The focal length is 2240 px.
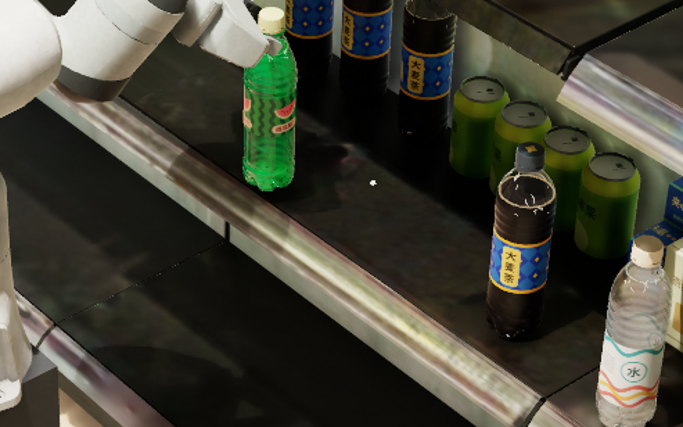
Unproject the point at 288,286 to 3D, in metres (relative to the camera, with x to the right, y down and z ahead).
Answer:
(-0.076, 0.105, 3.233)

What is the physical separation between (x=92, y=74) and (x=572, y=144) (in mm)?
579

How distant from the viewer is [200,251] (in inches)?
129.54

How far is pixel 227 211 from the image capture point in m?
2.691

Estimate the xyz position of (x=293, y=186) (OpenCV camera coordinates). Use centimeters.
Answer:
(-5.8, -3.2, 269.2)

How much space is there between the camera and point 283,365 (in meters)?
3.092

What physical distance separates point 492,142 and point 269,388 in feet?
1.855

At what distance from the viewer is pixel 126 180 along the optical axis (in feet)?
11.238

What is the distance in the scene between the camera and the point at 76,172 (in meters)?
3.438

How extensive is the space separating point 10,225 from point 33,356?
1083 millimetres

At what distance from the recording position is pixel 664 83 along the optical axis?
2.096 metres

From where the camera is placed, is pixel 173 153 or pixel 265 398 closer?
pixel 173 153

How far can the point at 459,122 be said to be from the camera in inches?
105.30

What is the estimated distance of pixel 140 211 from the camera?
3.364 metres

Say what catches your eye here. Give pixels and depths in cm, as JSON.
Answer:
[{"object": "water bottle", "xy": [632, 326], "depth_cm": 226.9}, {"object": "blue label bottle", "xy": [432, 63], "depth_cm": 269.4}, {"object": "green bottle", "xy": [266, 153], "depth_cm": 263.8}, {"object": "green can", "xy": [619, 178], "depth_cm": 253.1}]

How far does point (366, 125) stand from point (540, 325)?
42.6 centimetres
